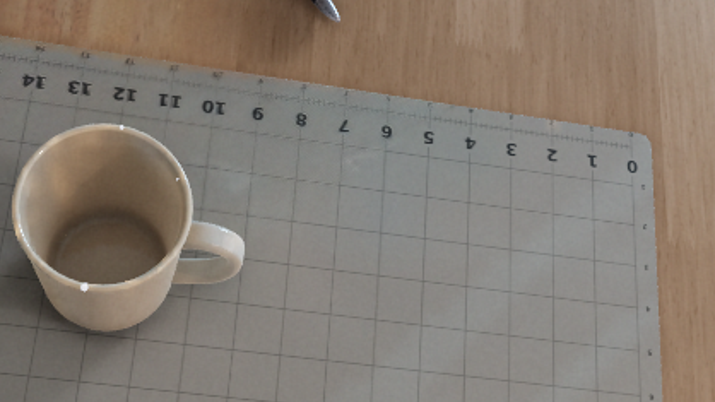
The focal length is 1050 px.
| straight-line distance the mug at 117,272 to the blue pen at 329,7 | 20.5 cm |
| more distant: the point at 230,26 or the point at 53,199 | the point at 230,26 |
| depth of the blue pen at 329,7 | 63.0 cm |
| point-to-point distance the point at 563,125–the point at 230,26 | 21.0 cm |
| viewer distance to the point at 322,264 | 58.1 cm |
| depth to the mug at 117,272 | 54.9 cm |
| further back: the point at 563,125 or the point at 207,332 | the point at 563,125 |
